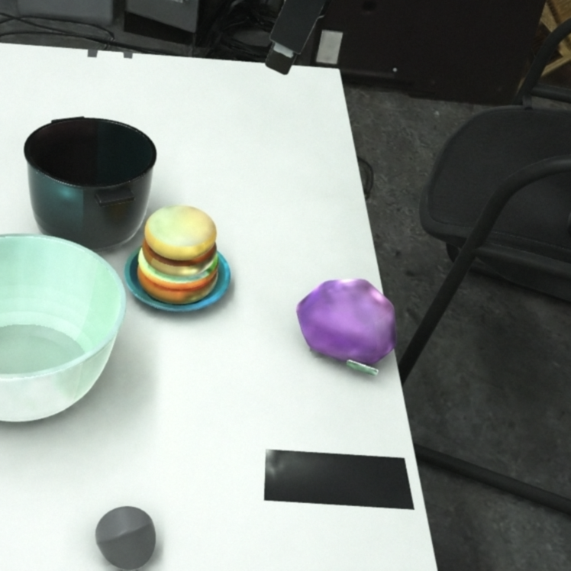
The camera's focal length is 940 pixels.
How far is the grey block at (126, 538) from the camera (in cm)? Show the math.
Actual size ≈ 3.9 cm
Opposite edges: (95, 538), (155, 538)
Size in the image = 155 − 95 = 60 px
Depth = focal length × actual size / size in the image = 940 × 3.9 / 60 = 61.1 cm
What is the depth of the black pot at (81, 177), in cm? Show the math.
Actual size ≈ 11.1 cm
Opposite edges: (27, 172), (150, 194)
Size in the image = √((150 − 27)² + (194 − 172)²) = 125 px
Depth = focal length × actual size / size in the image = 940 × 11.1 / 125 = 83.5 cm
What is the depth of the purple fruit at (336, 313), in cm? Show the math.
Actual size ≈ 8.3 cm
Opposite edges: (304, 297), (396, 343)
Size in the image = √((396 − 304)² + (343 − 297)²) = 103 px
Depth = focal length × actual size / size in the image = 940 × 8.3 / 103 = 75.7 cm
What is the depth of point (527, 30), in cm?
256.8
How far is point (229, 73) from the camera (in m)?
1.141
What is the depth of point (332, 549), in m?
0.643
